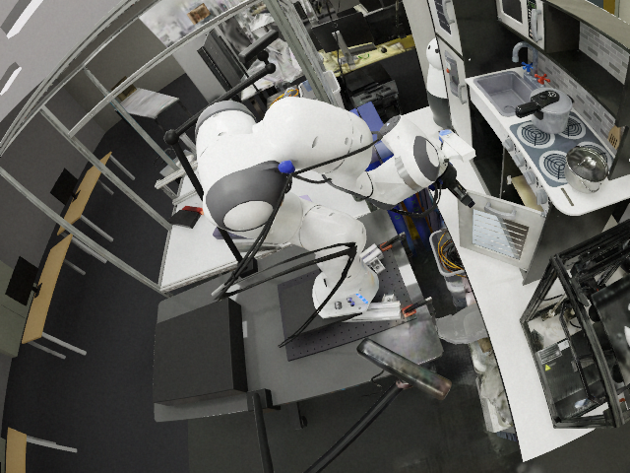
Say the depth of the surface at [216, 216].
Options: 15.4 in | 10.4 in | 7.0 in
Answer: 15.4 in
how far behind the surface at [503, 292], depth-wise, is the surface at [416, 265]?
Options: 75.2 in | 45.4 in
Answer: 45.4 in
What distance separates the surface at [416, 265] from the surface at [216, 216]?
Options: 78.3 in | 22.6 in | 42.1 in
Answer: 78.3 in
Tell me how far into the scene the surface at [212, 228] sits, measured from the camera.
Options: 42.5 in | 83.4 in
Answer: 83.4 in
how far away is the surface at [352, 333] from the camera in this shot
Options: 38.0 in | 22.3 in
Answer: 38.0 in
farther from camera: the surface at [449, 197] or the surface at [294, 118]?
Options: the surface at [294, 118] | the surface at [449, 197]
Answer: the surface at [449, 197]
